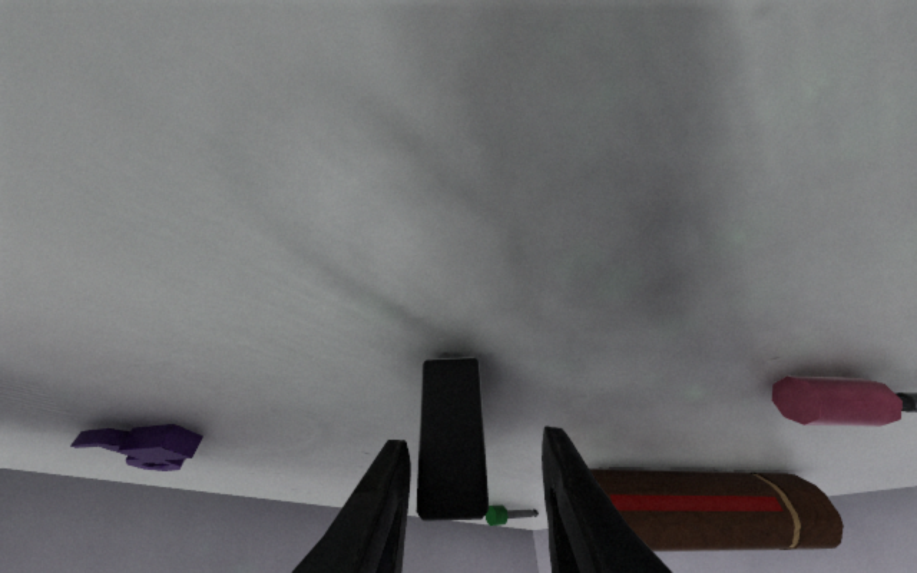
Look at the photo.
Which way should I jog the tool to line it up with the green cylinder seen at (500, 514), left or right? right
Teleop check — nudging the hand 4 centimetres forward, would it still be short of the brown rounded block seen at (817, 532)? Yes.
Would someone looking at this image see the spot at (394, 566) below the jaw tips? Yes.
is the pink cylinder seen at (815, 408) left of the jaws No.
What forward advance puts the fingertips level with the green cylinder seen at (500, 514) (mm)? 114
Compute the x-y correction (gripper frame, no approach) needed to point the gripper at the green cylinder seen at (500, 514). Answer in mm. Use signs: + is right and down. (39, 248)
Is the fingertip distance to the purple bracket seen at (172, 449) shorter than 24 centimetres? Yes.
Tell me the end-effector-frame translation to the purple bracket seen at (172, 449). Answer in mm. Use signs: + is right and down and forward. (-131, 41, 31)
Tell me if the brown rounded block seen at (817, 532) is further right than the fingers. Yes.
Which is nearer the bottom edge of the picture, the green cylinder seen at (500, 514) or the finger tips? The green cylinder seen at (500, 514).
